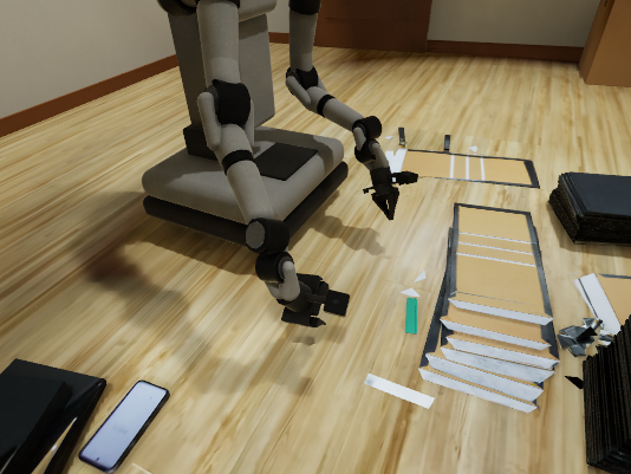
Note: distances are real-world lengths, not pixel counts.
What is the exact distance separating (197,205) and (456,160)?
40.22 inches

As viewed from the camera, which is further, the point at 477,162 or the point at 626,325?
the point at 477,162

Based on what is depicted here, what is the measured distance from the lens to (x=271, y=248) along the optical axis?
71.2cm

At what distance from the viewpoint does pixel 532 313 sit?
3.164ft

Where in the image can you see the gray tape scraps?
(585, 337)

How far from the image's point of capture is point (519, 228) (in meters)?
1.240

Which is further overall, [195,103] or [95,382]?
[195,103]

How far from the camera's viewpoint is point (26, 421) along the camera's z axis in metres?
0.688

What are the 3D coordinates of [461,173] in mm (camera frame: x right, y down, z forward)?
(533, -234, 1533)

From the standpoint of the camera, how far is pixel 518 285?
103.9cm

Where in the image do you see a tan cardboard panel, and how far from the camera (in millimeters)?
(495, 330), 931 millimeters

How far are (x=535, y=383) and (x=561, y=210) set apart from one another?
64.2 centimetres

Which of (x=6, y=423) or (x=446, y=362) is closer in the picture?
(x=6, y=423)

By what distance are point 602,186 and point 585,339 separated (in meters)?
0.516

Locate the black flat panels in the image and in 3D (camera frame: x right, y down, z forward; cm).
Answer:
(59, 443), at (-45.1, 36.4, 70.4)

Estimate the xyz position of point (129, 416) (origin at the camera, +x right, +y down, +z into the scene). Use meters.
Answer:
(-0.361, 0.348, 0.780)

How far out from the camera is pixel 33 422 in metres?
0.686

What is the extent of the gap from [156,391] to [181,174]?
60.2 cm

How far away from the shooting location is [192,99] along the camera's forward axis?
1.170 m

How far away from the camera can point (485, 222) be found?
126.8cm
